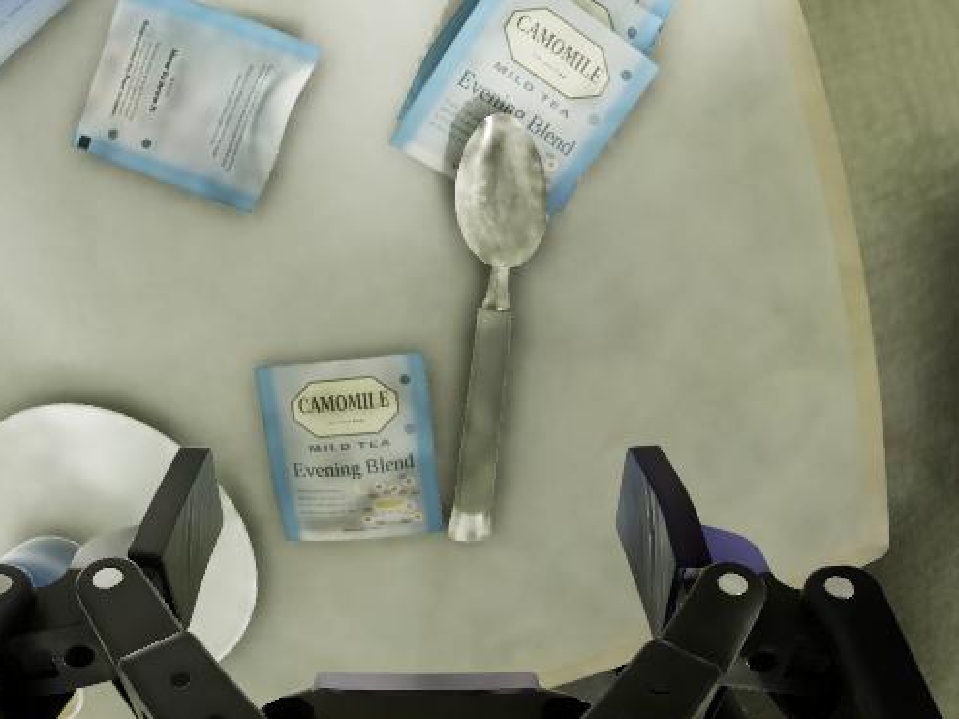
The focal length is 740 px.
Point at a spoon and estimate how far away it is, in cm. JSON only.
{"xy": [485, 218], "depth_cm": 26.0}
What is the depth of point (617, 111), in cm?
25.0
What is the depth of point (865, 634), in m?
0.088
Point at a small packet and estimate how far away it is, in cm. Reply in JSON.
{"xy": [188, 107], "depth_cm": 25.2}
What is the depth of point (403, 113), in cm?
25.6
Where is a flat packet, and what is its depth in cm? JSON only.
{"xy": [347, 481], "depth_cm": 27.9}
